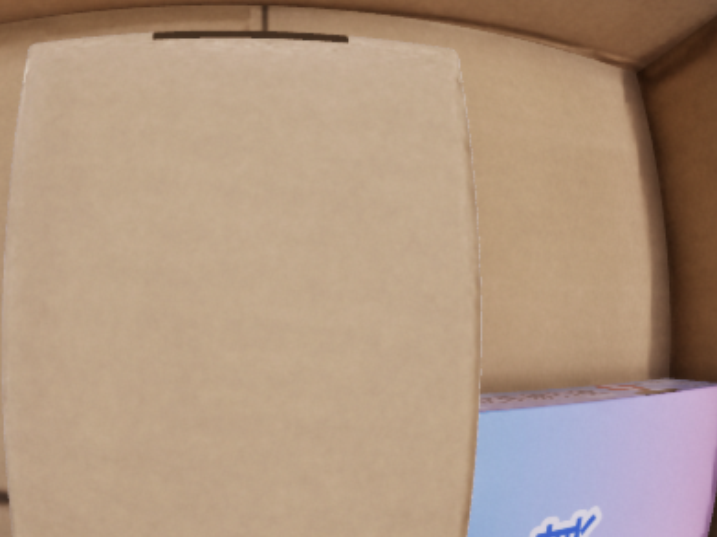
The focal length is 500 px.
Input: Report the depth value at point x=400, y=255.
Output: 79 millimetres
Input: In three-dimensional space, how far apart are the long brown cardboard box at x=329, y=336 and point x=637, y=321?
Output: 155 millimetres
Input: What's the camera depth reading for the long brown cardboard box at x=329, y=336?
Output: 75 millimetres
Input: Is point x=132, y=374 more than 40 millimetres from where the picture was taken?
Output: yep
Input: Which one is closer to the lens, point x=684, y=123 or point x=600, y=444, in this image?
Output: point x=600, y=444
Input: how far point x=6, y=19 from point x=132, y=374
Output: 153 millimetres
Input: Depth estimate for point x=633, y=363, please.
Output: 176 millimetres
